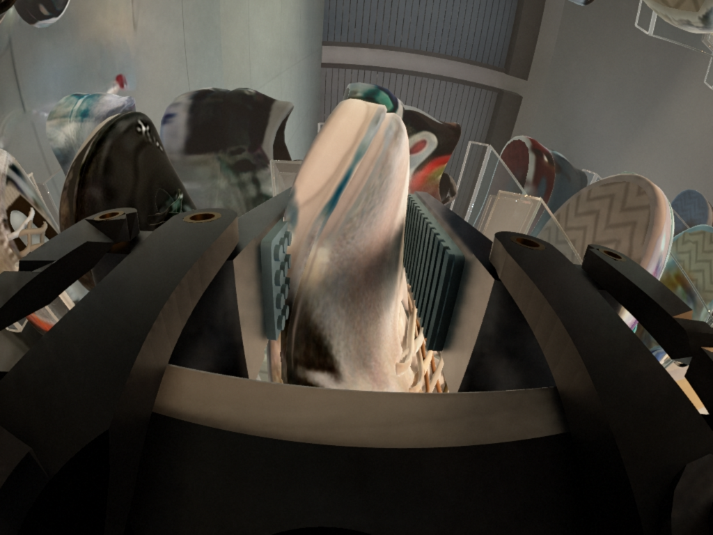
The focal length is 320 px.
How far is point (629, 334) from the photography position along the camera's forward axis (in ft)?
0.070

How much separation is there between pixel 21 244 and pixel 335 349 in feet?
1.006

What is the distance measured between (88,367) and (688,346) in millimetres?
54

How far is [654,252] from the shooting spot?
11.7 cm

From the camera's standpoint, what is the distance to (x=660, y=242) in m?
0.116

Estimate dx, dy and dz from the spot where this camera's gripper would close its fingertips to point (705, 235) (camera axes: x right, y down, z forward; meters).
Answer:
(0.331, -0.014, 0.055)

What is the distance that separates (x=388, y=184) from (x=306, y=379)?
5.2cm

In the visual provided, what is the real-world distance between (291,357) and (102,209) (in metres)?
0.147

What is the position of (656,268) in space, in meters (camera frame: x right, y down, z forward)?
(0.168, 0.001, 0.119)

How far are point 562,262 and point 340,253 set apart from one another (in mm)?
45

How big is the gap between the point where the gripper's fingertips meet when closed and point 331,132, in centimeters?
4.7

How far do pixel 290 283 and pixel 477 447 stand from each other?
0.057 meters

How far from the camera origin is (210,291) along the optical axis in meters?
0.042

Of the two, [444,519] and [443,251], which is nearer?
[444,519]

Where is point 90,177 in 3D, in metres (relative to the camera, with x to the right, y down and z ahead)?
(-0.146, -0.049, 0.125)

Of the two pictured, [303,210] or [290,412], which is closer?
[290,412]

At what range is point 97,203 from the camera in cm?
13.0

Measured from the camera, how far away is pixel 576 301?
27 mm

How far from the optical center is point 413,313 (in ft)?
0.396

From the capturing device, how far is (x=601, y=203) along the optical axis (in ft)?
0.512

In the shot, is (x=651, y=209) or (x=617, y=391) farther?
(x=651, y=209)

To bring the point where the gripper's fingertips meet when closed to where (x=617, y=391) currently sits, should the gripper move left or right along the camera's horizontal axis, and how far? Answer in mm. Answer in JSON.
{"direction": "right", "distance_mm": 16}

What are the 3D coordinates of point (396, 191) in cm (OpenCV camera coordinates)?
(0.9, -1.8, 7.1)

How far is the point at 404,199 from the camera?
0.079m

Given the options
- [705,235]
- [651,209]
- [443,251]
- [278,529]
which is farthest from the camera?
[705,235]

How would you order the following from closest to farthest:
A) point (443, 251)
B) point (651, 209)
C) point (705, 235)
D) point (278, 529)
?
point (278, 529)
point (443, 251)
point (651, 209)
point (705, 235)

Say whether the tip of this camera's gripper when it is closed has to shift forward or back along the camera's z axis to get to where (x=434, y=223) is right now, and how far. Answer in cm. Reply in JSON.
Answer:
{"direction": "back", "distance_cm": 3.8}
